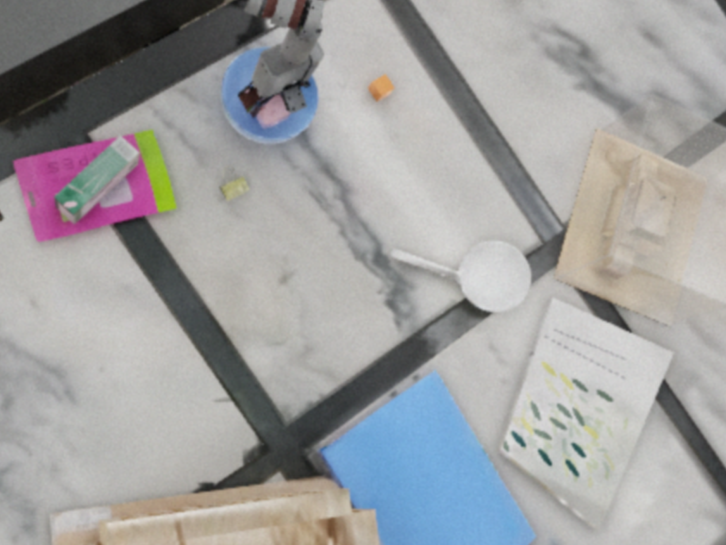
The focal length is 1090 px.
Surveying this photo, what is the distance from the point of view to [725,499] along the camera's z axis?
1.803 metres

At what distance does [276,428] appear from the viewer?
1635 mm

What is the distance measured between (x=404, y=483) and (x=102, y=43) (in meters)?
0.833

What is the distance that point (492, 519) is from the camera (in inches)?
66.16

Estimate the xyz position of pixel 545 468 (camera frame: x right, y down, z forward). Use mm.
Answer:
(288, 309, 1710)

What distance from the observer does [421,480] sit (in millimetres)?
1661

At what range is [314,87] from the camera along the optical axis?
168.0 cm

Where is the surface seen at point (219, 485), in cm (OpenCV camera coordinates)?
(-20.8, 31.0, 159.7)

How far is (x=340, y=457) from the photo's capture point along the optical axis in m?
1.630

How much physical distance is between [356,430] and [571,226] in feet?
1.678

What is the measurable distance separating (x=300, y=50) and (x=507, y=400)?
0.656 meters

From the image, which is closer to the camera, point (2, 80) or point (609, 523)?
point (2, 80)

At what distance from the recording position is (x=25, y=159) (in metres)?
1.613

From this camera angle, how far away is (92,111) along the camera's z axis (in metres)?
1.658

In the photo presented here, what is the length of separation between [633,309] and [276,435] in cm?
64.2

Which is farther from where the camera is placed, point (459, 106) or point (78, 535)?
point (459, 106)

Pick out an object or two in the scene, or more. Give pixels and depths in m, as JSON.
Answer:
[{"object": "white round utensil", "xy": [500, 278], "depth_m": 1.769}, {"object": "pink package", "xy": [152, 197], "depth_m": 1.646}, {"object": "green white tablet box", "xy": [97, 171], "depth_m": 1.578}, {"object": "blue folder", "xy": [431, 457], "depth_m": 1.674}, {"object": "white patterned book", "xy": [575, 400], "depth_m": 1.746}]

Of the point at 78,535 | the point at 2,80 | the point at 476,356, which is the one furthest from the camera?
the point at 476,356
